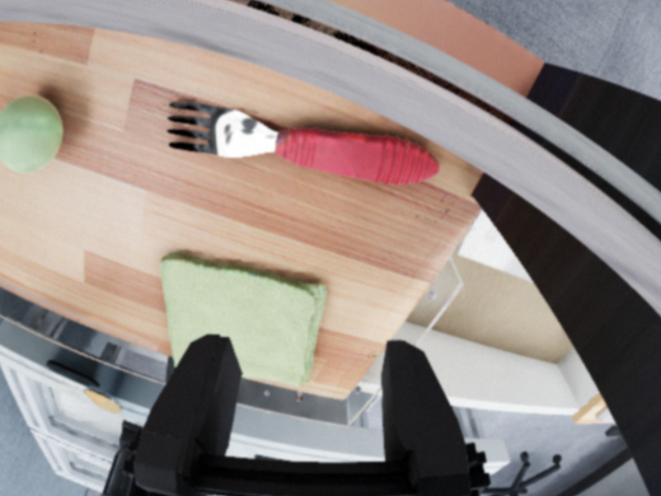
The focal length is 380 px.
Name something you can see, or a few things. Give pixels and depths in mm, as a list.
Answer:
- toddler fork [355,163]: 170 mm
- green rounded toy [29,141]: 135 mm
- green napkin [271,307]: 226 mm

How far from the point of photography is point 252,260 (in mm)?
218

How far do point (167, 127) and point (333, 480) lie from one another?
0.170 meters

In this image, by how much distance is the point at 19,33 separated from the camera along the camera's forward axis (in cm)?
13.3

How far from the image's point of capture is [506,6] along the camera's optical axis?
21.93 inches

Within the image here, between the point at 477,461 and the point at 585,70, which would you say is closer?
the point at 477,461

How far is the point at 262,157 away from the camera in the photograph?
183 millimetres

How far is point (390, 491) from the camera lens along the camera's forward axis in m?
0.080

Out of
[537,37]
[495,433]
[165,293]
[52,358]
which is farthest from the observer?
[495,433]

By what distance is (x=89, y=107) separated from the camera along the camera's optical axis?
162 millimetres

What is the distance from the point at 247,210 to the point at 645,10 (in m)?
0.970

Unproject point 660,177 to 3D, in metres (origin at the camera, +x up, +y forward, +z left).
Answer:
(0.021, 0.083, -0.101)

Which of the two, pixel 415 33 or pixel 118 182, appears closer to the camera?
pixel 415 33

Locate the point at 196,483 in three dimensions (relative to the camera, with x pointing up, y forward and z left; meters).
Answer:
(-0.062, 0.081, 0.035)

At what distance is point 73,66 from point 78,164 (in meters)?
0.057

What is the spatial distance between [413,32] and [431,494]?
17.4 cm

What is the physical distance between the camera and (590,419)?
0.374 m

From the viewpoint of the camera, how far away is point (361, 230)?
20.8 cm
